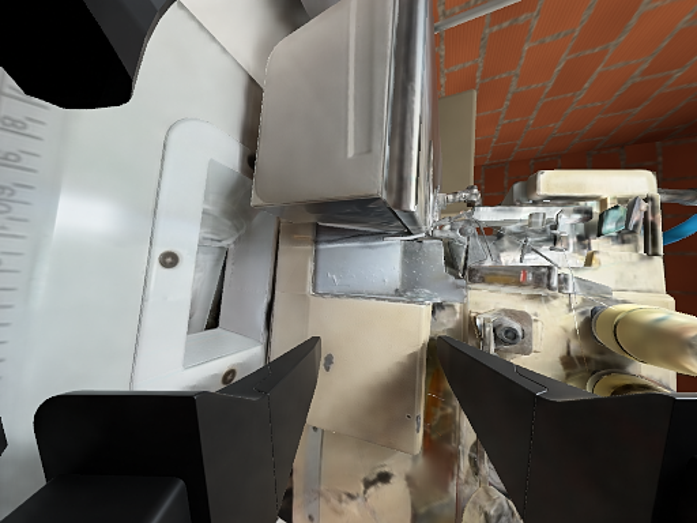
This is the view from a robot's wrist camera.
- What's the camera's distance to the cream tension knob @ 658,339? Measure in inches.
- 2.6 inches
- The cream tension knob @ 658,339 to pixel 558,357, how far? Measure in inches.
- 1.5 inches
- Using depth, how far is pixel 306,194 from pixel 483,290? Measure in inches.
- 4.0 inches
- Measure the straight-line distance from pixel 373,0 to pixel 611,180. Measure in inches.
- 5.5 inches
- If I'm looking through this camera, how far away is pixel 637,225? Measure in inches.
- 4.0 inches
- how far is pixel 339,128 from pixel 637,225 in real life
Measure in inches.
- 5.9 inches
